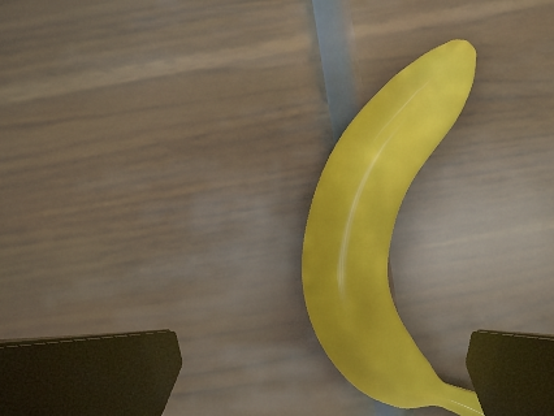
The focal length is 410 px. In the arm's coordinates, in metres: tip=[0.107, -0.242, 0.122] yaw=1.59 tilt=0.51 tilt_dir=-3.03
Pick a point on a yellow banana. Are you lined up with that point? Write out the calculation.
Yellow banana: pixel (350, 239)
Going straight down, the gripper lands at: (334, 300)
Offset right in the image ≈ 0.006 m
Offset up in the image ≈ 0.024 m
Image right, in the arm's axes = (cos(yaw), sin(yaw)) = (cos(1.59), sin(1.59)) = (-0.019, 1.000)
Image up, in the arm's axes = (-sin(yaw), cos(yaw)) = (-1.000, -0.019)
Move = offset right · image right + offset up · image up = 0.006 · (-0.019, 1.000) + 0.024 · (-1.000, -0.019) = (-0.024, 0.006) m
New position = tip + move = (0.107, -0.242) + (-0.024, 0.006) = (0.083, -0.236) m
Length of the move = √((-0.024)² + 0.006²) = 0.025 m
Lined up (within 0.02 m)? 0.025 ≥ 0.02, so no
